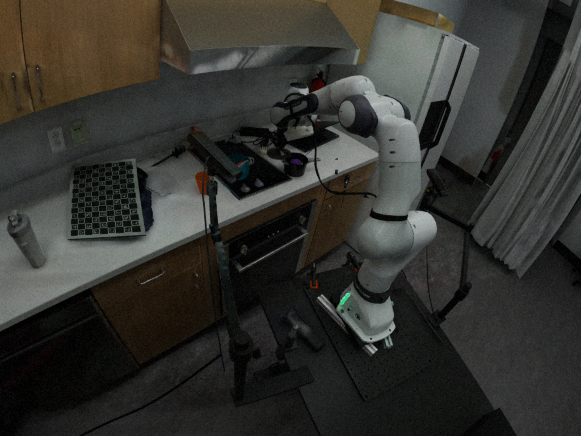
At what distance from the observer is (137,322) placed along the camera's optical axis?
1.127 m

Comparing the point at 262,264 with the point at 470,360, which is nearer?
the point at 262,264

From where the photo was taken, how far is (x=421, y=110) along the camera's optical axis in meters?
1.533

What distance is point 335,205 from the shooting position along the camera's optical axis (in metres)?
1.792

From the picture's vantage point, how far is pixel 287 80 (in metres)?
1.739

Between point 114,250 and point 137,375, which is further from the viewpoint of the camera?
point 137,375

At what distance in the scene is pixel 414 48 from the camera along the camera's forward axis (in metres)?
1.399

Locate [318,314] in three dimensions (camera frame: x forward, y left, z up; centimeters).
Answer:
(97.5, -9.4, -32.6)

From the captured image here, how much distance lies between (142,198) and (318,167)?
2.883ft

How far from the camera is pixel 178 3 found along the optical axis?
701 millimetres

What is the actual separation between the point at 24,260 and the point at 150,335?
681 mm

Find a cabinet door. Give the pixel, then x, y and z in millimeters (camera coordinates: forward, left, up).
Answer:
(184, 314), at (1342, 514, -464)

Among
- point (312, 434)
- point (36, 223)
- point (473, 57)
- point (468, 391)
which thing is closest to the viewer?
point (468, 391)

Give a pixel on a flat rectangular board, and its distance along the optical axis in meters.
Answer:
(110,185), 1.064 meters

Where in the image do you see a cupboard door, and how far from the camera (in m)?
(334,230), 2.007 m

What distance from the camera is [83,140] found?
1.091m

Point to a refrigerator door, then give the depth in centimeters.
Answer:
(443, 74), 140.6 centimeters

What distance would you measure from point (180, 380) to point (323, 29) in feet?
5.977

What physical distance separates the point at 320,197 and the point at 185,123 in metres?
0.821

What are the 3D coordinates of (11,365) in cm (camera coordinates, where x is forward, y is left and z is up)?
(67.7, 104.1, -54.9)

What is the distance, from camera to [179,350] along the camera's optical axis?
5.040 feet
